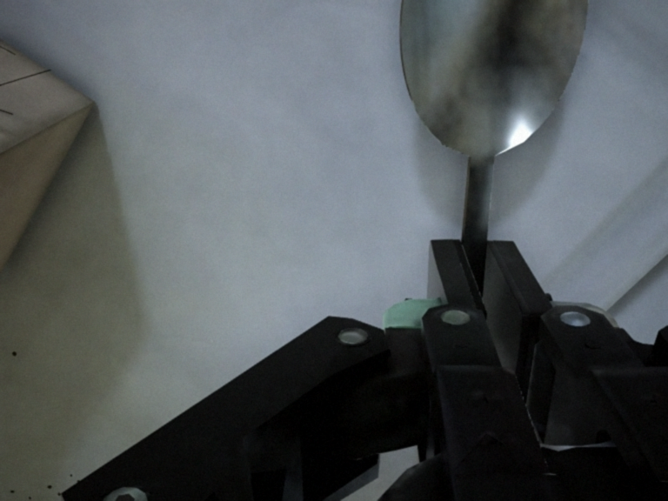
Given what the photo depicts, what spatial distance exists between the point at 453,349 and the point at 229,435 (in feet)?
0.131

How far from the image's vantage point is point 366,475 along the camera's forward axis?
12.5 cm

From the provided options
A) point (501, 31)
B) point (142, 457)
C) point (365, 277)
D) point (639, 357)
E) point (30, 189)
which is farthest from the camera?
point (365, 277)

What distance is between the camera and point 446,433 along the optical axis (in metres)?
0.092

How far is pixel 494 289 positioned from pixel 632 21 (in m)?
0.075

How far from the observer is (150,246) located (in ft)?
0.677

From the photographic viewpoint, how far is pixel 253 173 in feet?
0.641

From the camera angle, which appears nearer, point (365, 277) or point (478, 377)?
point (478, 377)

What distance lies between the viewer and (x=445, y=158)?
19.0cm

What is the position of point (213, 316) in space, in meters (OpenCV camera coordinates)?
(-0.036, 0.019, 0.214)

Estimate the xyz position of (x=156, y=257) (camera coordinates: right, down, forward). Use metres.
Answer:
(-0.051, 0.002, 0.208)

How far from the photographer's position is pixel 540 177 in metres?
0.190

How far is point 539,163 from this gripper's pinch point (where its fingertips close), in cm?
4.0

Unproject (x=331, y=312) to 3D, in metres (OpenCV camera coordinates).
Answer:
(-0.001, 0.018, 0.211)

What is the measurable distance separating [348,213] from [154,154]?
5.5 cm

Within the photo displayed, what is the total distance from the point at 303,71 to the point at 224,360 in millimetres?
91

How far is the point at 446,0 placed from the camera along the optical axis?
0.146m

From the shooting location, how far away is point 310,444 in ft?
0.426

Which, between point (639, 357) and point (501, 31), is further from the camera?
point (501, 31)

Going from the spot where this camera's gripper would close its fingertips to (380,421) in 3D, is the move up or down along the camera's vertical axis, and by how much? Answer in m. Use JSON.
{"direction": "down", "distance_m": 0.022}

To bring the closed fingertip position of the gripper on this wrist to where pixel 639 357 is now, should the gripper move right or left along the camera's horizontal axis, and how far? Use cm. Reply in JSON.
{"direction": "right", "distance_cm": 2.1}

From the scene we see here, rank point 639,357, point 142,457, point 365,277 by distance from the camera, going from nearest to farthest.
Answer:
point 142,457 → point 639,357 → point 365,277

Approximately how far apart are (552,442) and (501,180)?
0.285 feet

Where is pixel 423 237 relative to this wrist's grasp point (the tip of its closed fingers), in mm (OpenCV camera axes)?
(-7, -10, 27)

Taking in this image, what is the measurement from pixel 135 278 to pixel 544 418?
0.127 m

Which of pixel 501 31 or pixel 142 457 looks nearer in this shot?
pixel 142 457

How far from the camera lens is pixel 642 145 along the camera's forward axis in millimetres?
185
